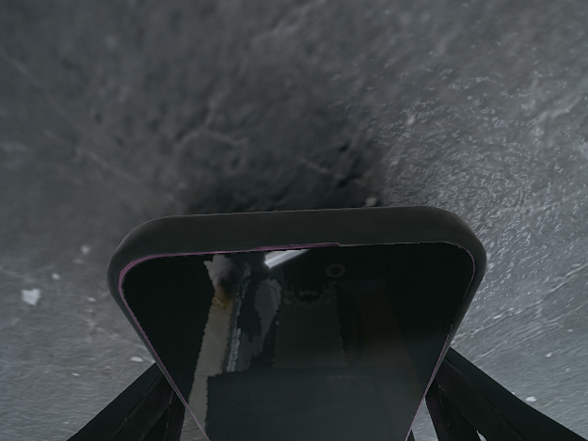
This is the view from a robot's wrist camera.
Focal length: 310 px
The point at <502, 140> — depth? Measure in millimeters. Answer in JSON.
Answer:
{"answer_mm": 74}
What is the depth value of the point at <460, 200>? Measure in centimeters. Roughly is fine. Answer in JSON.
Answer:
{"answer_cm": 8}
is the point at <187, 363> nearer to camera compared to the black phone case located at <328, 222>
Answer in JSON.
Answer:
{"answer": false}
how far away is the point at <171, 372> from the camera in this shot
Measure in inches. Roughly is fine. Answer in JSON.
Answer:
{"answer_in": 3}
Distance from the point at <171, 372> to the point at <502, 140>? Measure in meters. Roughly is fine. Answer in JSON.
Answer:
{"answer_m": 0.10}
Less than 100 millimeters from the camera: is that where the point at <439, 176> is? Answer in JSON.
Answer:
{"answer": true}
